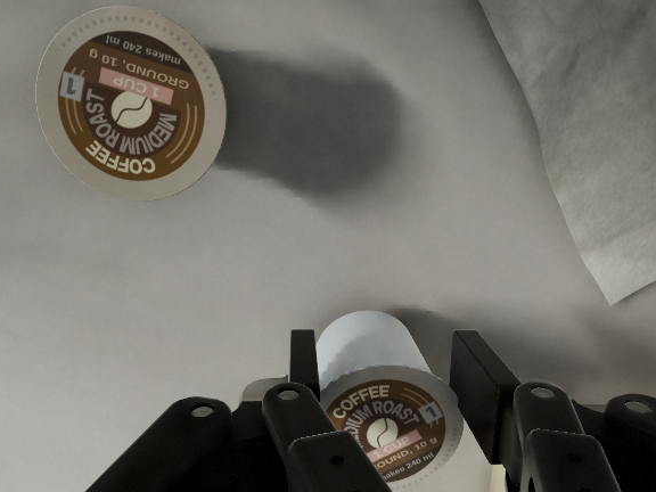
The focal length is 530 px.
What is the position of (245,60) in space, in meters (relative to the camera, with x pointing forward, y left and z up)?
(0.179, 0.028, 0.062)

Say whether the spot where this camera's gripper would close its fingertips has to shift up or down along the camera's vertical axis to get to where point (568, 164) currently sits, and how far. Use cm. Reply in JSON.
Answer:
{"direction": "up", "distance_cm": 6.4}

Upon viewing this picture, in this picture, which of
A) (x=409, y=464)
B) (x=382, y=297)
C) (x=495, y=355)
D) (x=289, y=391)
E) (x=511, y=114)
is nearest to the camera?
(x=289, y=391)

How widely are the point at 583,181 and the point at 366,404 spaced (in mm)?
113

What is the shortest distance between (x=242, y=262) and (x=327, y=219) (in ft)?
0.120

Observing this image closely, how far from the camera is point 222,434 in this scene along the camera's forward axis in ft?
0.352

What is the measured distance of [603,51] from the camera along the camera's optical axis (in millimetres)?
180

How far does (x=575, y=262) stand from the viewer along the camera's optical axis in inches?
8.17

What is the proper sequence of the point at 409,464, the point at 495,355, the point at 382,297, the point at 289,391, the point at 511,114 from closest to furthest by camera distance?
the point at 289,391 < the point at 495,355 < the point at 409,464 < the point at 511,114 < the point at 382,297

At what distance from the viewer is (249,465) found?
11.1 cm

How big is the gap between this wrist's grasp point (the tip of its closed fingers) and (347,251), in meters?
0.049

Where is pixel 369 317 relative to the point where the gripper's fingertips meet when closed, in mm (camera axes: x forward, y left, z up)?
(24, 2, 10)

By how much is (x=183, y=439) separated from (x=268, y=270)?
107 mm

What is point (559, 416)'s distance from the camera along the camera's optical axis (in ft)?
0.369

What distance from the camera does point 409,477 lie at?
170mm

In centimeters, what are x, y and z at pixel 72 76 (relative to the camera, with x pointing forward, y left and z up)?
(13.7, 6.7, 4.4)

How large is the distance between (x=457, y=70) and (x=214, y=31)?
0.083 m

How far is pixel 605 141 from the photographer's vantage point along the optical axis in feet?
0.625

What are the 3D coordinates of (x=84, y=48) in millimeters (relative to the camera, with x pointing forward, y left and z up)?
(135, 62, 51)

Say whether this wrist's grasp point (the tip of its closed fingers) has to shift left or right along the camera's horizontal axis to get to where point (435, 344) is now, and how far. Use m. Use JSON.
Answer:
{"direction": "right", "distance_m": 0.027}

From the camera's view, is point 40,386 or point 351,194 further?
point 40,386

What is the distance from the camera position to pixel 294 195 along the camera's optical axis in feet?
0.639

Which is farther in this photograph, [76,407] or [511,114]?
[76,407]

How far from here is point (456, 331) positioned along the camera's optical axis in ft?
0.533

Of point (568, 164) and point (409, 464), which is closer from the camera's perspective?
point (409, 464)

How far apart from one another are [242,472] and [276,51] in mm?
131

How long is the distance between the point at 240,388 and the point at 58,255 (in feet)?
0.292
